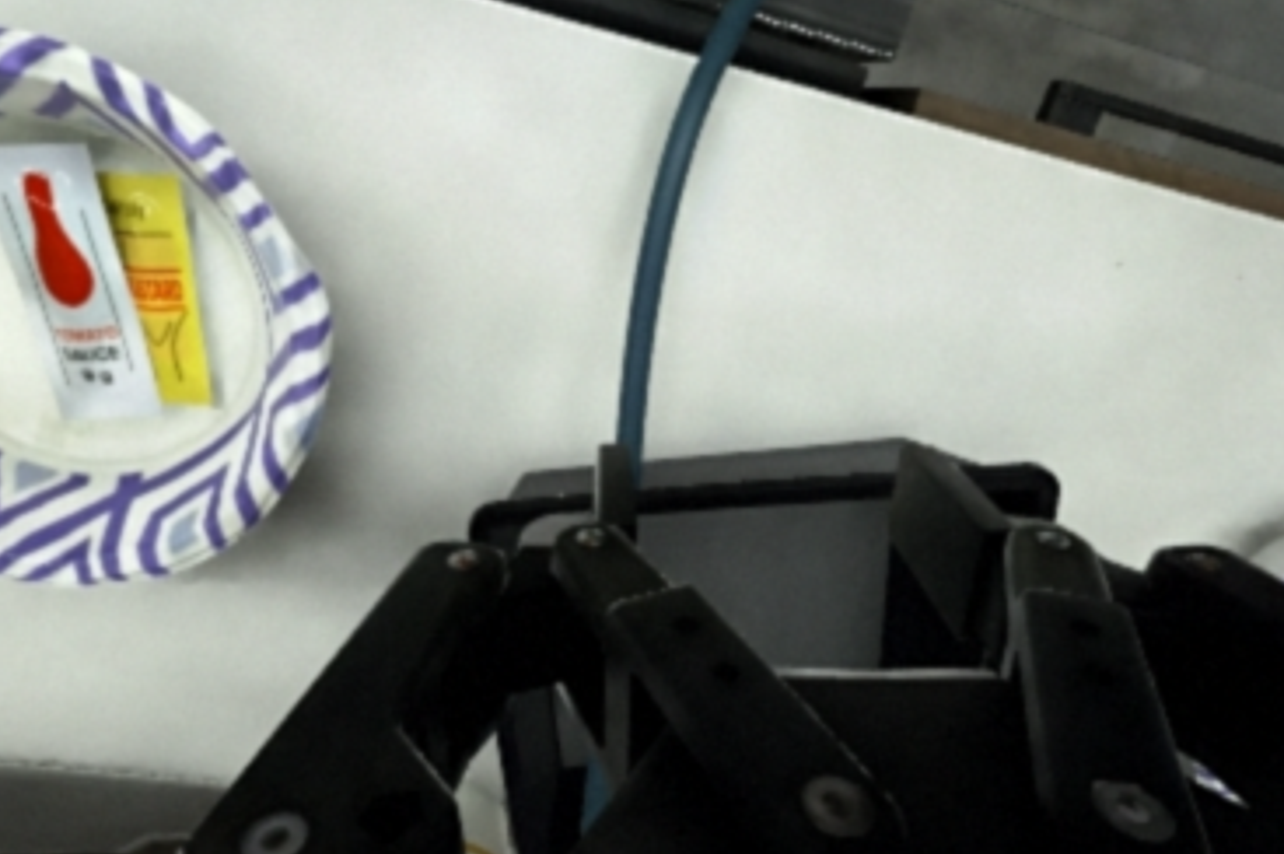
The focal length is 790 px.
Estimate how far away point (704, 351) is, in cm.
26.4
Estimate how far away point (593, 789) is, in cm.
26.4
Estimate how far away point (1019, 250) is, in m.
0.262
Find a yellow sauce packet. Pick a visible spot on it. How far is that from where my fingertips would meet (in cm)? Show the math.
Where the fingertips would meet: at (757, 479), depth ≈ 16.8 cm
Yellow sauce packet: at (173, 323), depth ≈ 23.5 cm
Forward = object depth - fingertip depth = 23.5 - 16.8 = 6.7 cm
Right of the fingertips ≈ -16.2 cm
Down from the fingertips ≈ -4.1 cm
Total distance = sqrt(forward^2 + right^2 + down^2) = sqrt(6.7^2 + (-16.2)^2 + (-4.1)^2) = 18.0 cm
